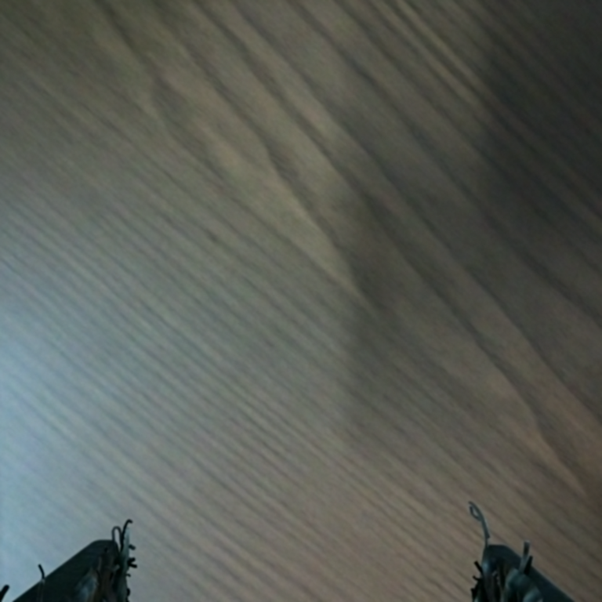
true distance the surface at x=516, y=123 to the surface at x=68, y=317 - 17.4 centimetres
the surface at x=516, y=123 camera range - 23.6 centimetres
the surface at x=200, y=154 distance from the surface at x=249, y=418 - 9.2 centimetres
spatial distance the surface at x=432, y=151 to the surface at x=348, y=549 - 14.5 centimetres
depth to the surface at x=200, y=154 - 21.8 centimetres
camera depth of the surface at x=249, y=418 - 21.9 centimetres
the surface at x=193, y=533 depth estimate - 21.5 centimetres
